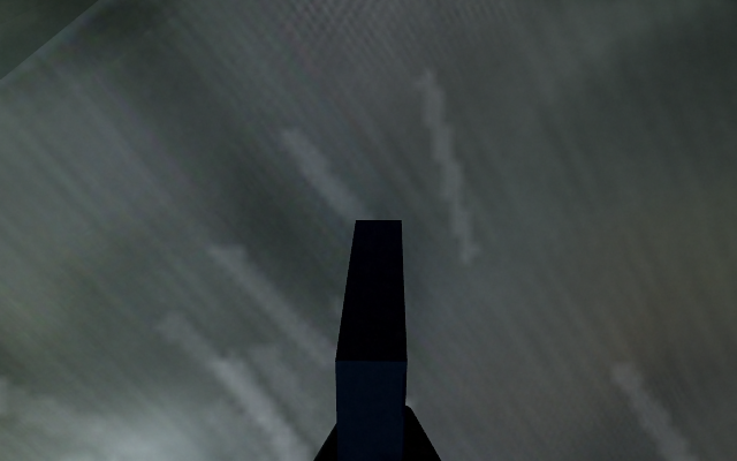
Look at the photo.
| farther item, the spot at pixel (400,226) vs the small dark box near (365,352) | the spot at pixel (400,226) |
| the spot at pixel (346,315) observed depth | 8.7 centimetres |
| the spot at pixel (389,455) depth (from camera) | 8.3 centimetres |
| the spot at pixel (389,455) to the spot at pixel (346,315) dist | 2.3 centimetres |
